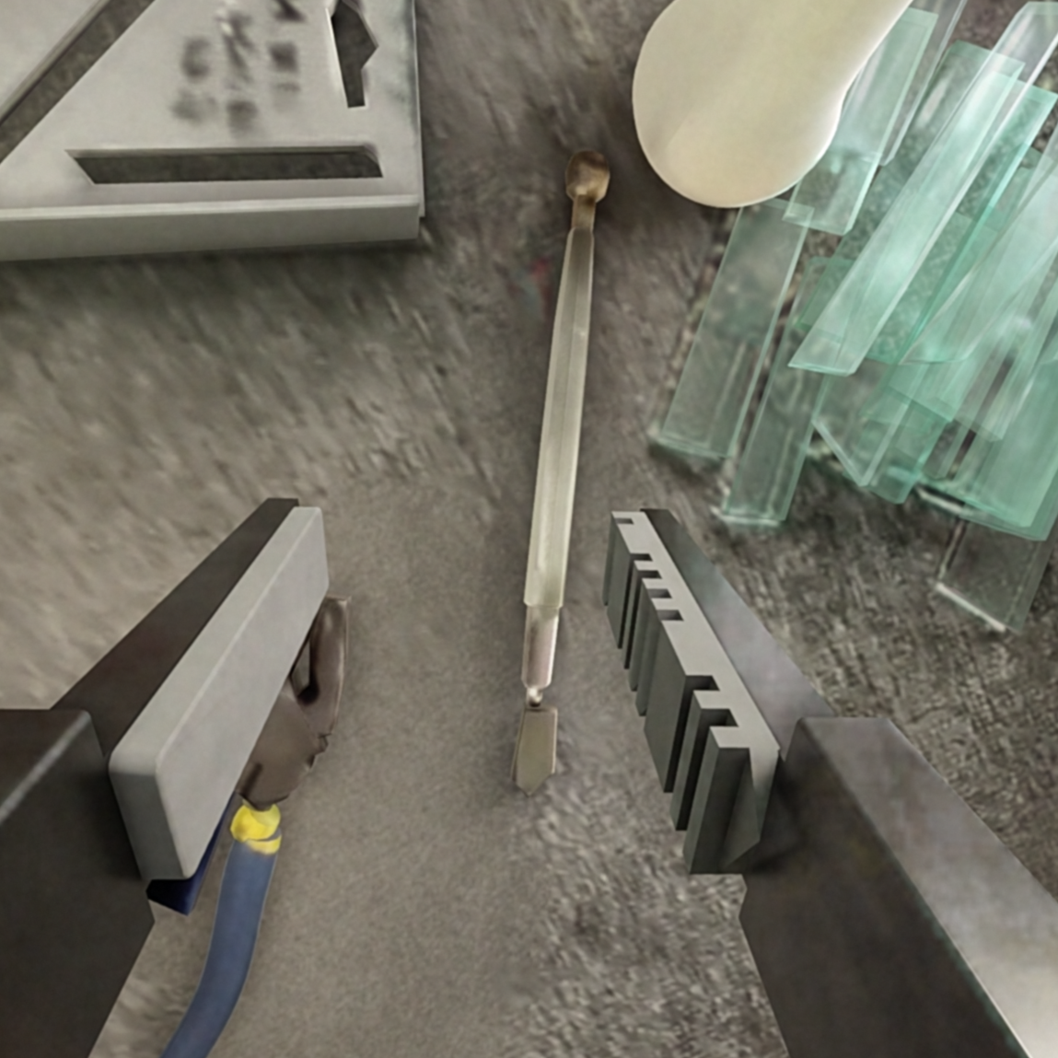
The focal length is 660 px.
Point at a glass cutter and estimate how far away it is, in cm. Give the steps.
Position in the image: (543, 619)
Edge pixels: (530, 794), (576, 226)
Size in pixels = sqrt((576 - 530)**2 + (794 - 226)**2) = 570 px
Real size ~ 16.5 cm
Depth = focal length * real size / size in pixels = 660 * 16.5 / 570 = 19.1 cm
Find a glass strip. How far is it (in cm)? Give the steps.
Position in the image: (709, 369)
Edge pixels: (694, 449), (778, 199)
Size in pixels = sqrt((778 - 694)**2 + (449 - 199)**2) = 264 px
Real size ~ 7.8 cm
Depth = focal length * real size / size in pixels = 660 * 7.8 / 264 = 19.5 cm
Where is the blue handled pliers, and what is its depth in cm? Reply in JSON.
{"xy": [244, 901], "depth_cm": 18.5}
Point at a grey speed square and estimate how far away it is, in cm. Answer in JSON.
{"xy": [224, 65], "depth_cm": 17.8}
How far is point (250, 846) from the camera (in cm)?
18.4
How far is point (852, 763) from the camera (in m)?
0.036
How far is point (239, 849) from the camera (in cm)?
18.4
